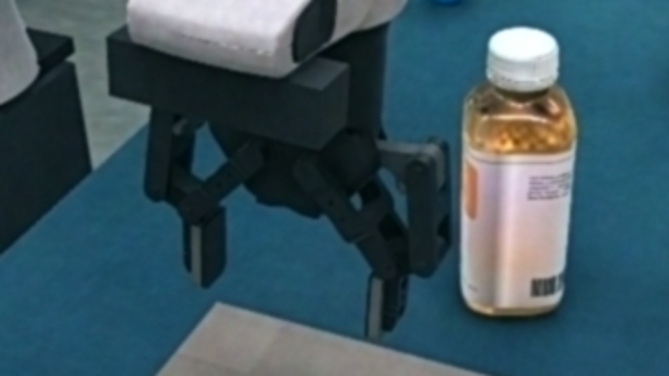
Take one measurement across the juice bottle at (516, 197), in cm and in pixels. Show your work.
Actual size ≈ 6.3 cm
Edge pixels: (462, 196), (570, 199)
Apparent size = sqrt((570 - 462)^2 + (199 - 196)^2) = 108 px
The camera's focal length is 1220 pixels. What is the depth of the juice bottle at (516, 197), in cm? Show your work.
Depth = focal length * actual size / apparent size = 1220 * 6.3 / 108 = 71.2 cm
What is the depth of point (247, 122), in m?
0.46
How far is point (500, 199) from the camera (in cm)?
70.2
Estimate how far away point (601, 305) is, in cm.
77.0
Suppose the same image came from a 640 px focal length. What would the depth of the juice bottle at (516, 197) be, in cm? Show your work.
Depth = focal length * actual size / apparent size = 640 * 6.3 / 108 = 37.3 cm
